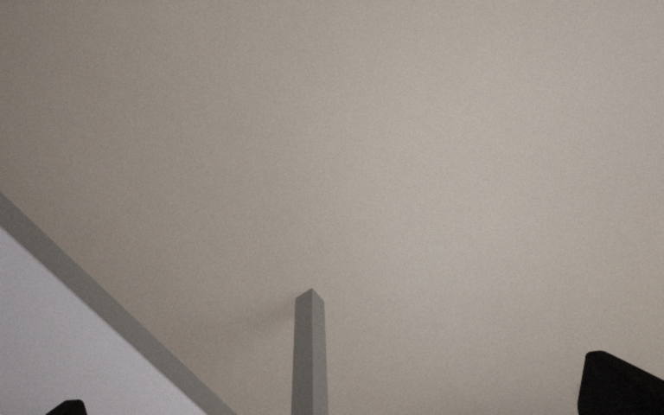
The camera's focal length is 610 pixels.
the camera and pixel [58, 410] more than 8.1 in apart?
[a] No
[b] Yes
[a] No
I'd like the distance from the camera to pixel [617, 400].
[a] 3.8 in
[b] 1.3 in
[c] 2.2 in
[a] 3.8 in
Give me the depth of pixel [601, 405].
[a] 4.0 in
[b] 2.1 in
[a] 4.0 in
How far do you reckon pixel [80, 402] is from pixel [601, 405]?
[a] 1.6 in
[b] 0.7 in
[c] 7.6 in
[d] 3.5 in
[d] 3.5 in
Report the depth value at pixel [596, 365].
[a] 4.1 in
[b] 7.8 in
[a] 4.1 in
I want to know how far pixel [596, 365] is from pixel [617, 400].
0.3 in
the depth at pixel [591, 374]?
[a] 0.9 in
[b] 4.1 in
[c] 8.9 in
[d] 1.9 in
[b] 4.1 in
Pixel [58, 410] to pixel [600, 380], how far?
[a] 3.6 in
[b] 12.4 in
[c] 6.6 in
[a] 3.6 in
